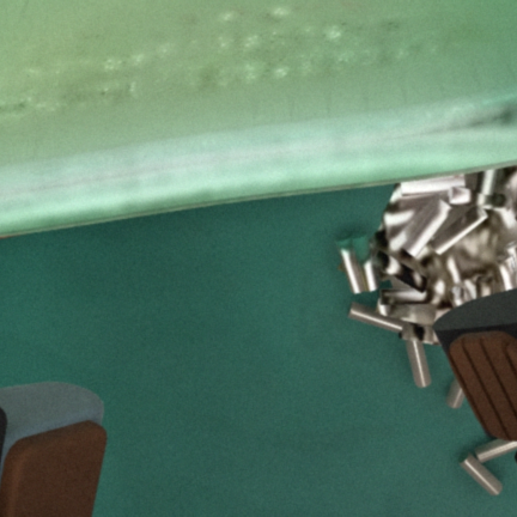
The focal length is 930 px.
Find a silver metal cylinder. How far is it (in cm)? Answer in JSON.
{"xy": [366, 317], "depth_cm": 27.4}
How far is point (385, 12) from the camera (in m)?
0.21
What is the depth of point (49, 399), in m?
0.14
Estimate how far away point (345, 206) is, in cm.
26.4
